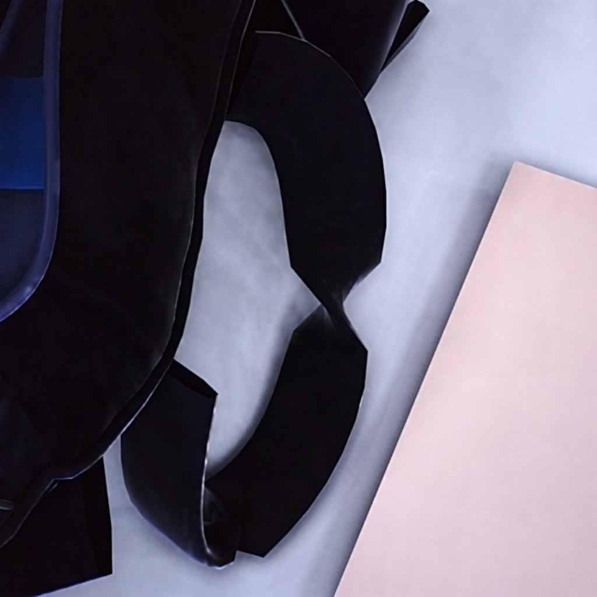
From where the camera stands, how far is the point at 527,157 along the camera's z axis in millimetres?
344

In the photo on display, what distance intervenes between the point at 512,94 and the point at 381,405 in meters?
0.12

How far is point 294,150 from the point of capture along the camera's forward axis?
27.1 cm

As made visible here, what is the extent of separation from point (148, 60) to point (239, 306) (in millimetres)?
99

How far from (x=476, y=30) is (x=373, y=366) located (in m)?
0.13

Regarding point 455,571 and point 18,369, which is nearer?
point 18,369

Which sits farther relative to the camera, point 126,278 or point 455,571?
point 455,571

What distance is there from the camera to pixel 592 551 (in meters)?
0.26

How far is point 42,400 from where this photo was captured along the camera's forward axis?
0.673 feet

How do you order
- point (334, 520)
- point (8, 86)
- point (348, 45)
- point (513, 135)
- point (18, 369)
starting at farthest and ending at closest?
point (513, 135) → point (348, 45) → point (334, 520) → point (8, 86) → point (18, 369)

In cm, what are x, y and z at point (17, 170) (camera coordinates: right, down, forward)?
(-5.8, -2.6, 23.3)

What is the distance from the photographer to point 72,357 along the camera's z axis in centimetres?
20.8

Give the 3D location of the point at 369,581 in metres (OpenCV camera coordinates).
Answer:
(0.016, 0.065, 0.258)

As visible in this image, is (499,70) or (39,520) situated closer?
(39,520)

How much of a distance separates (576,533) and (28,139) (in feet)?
0.50

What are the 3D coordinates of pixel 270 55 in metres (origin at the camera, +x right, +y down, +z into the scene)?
(-0.006, -0.055, 0.253)

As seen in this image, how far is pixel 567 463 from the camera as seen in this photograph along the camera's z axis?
27.3 centimetres

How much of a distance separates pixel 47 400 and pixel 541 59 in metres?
0.22

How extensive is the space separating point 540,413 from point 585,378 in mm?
16

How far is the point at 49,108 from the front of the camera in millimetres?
202

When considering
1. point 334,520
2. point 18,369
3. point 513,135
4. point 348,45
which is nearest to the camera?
point 18,369

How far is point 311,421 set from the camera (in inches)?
11.07

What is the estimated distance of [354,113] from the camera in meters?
0.27
